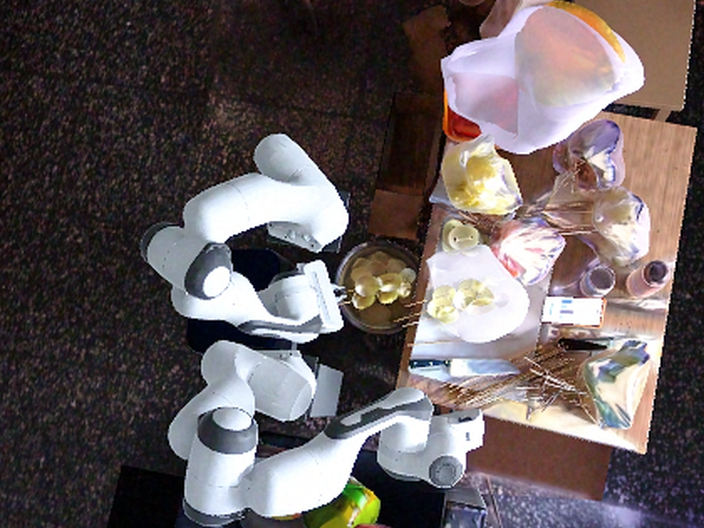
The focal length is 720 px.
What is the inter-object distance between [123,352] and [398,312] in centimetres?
96.8

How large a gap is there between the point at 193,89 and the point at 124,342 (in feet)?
3.03

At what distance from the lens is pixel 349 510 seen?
171.9 centimetres

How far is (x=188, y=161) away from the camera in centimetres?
256.8

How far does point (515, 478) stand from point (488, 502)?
11.1 cm

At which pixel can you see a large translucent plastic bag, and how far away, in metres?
(523, 79), 1.791 metres

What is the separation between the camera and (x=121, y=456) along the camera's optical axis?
2.39 m

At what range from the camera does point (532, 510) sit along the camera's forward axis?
2185mm

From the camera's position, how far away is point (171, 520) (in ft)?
7.62

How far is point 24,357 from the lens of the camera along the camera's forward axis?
249.8cm

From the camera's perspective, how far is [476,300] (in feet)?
6.17

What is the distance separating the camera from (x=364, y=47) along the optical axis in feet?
8.43

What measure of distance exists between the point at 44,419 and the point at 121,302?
1.495 ft

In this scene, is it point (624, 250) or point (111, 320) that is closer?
point (624, 250)

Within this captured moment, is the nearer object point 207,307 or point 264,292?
point 207,307

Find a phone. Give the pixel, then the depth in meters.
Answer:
[564,310], 1.823 meters

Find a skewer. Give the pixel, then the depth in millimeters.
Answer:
(381, 282), 2078 millimeters

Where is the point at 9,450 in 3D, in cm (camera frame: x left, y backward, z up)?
(112.9, -244.0, -61.5)

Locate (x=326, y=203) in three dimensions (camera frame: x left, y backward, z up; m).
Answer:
(0.056, -1.606, 0.134)

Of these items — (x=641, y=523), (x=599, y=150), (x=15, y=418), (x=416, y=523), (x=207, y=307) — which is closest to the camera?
(x=207, y=307)
